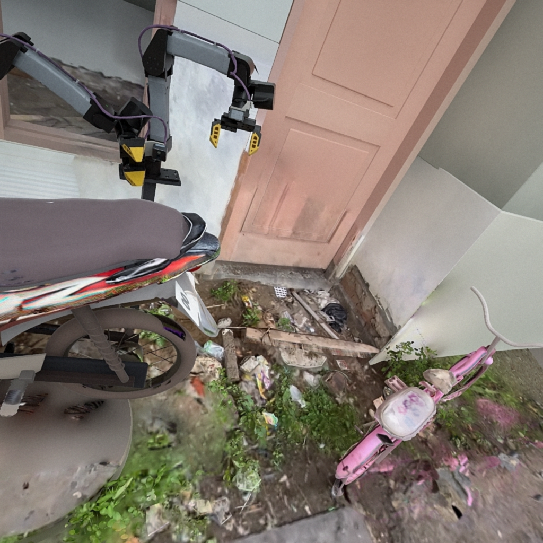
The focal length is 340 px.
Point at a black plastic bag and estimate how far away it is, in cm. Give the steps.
Location: (339, 311)
Edges: (329, 303), (342, 328)
Size in pixels = √((342 − 329)² + (328 − 303)²) = 28 px
True size ≈ 19.6 cm
Distance = focal length × true size ÷ size in pixels = 340 × 19.6 ÷ 28 = 238.0 cm
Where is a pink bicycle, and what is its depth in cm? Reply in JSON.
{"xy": [397, 426], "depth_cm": 125.5}
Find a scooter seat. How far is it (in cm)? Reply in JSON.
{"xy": [154, 231], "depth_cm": 84.1}
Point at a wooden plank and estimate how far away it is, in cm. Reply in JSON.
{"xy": [271, 339], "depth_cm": 183.9}
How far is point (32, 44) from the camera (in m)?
0.864
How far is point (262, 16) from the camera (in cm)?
124.1
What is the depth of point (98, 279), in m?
0.843
